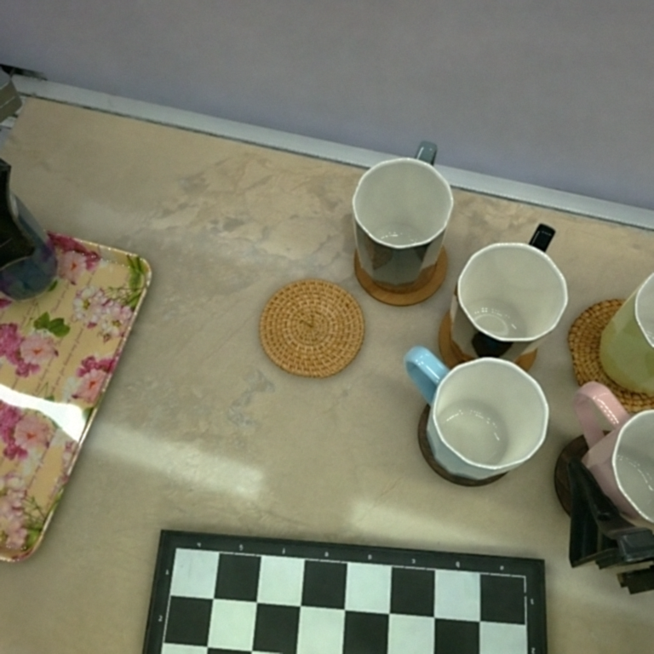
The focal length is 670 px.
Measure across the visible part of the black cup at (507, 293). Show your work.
Physical span ~ 8.6 cm
Opposite edges: (454, 293), (566, 293)
Apparent span = 566 - 454 = 112 px
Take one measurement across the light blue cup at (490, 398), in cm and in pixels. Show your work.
Physical span ~ 8.5 cm
Opposite edges: (428, 419), (538, 383)
Apparent span = sqrt((538 - 428)**2 + (419 - 383)**2) = 116 px
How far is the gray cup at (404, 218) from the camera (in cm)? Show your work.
Physical span ~ 11.5 cm
Opposite edges: (392, 159), (417, 283)
Apparent span = sqrt((417 - 392)**2 + (283 - 159)**2) = 126 px
Distance from the camera = focal length * physical span / apparent span = 670 * 11.5 / 126 = 61.2 cm
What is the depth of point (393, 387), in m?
0.619
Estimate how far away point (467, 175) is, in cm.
71.2
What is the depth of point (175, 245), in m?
0.680
